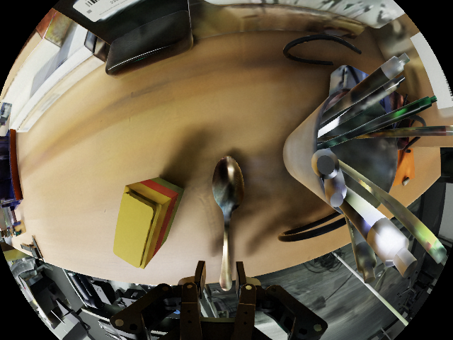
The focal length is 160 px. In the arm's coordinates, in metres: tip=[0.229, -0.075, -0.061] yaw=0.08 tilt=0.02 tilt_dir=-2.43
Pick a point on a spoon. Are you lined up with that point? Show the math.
Spoon: at (228, 197)
Where the gripper would land: (221, 260)
Gap right in the image: about 0.008 m
Gap up in the image: about 0.075 m
Image right, in the arm's axes = (cos(yaw), sin(yaw)) = (cos(0.08), sin(0.08)) = (0.997, 0.080)
Image up, in the arm's axes = (-sin(yaw), cos(yaw)) = (-0.080, 0.997)
Move = gap right * image right + gap up * image up = 0.008 * (0.997, 0.080) + 0.075 * (-0.080, 0.997) = (0.002, 0.075) m
Goal = tip + move = (0.229, -0.075) + (0.002, 0.075) = (0.231, 0.000) m
Length of the move = sqrt(0.002^2 + 0.075^2) = 0.075 m
Lined up (within 0.02 m)? 0.075 >= 0.02, so no
